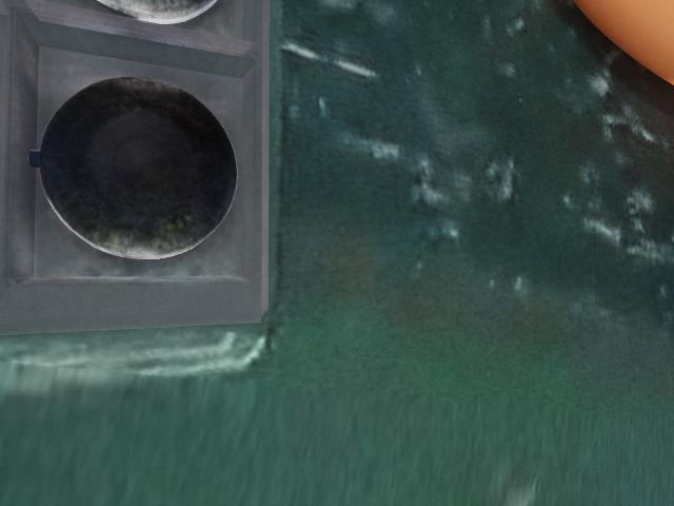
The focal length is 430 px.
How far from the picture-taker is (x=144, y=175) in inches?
4.09

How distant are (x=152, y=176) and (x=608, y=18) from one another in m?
0.18

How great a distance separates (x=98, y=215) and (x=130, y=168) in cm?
1.3

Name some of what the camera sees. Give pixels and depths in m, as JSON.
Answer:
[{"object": "dark round disc", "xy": [139, 172], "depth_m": 0.104}]

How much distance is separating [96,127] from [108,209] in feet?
0.06

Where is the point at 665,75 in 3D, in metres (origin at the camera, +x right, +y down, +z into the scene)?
(0.138, -0.075, 0.182)

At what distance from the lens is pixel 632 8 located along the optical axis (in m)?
0.16

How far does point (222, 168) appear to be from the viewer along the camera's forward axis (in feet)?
0.37

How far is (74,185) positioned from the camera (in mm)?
100

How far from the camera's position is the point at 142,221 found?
104 millimetres

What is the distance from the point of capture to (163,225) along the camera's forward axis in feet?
0.35

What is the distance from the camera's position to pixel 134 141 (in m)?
0.10

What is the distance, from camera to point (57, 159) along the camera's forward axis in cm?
9.9

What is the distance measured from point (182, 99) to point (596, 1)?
6.19 inches

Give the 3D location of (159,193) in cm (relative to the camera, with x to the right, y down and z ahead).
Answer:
(-4.3, -1.4, 10.6)
